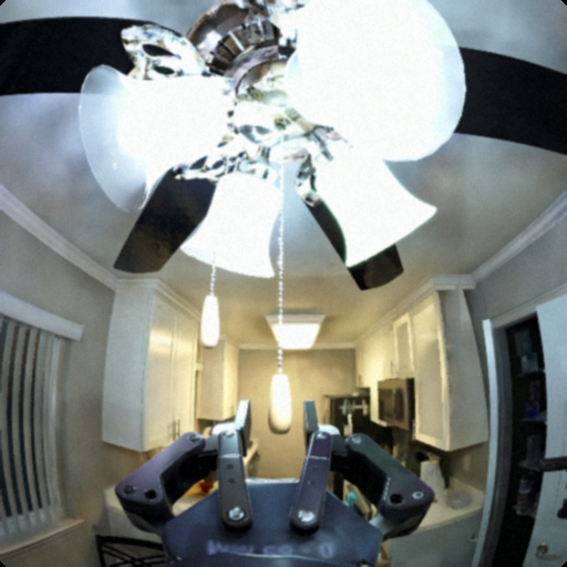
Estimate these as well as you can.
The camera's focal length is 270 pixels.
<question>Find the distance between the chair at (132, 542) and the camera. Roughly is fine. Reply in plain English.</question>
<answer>Approximately 83 cm.</answer>
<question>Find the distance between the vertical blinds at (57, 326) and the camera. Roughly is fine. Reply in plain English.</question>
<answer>Approximately 100 cm.</answer>
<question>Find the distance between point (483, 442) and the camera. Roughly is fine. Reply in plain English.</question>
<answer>Approximately 118 cm.</answer>
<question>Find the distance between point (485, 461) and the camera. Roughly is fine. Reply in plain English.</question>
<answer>Approximately 110 cm.</answer>
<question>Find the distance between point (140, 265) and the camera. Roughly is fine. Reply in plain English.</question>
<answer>Approximately 69 cm.</answer>
